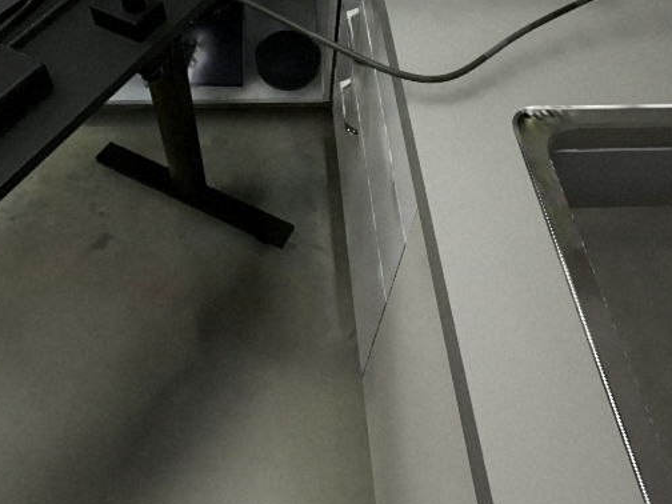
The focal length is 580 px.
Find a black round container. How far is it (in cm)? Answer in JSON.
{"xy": [282, 48], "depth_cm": 171.3}
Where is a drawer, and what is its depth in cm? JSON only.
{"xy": [379, 139], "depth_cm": 100.4}
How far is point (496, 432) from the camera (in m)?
0.446
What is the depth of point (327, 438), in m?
1.306
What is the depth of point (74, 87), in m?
0.596
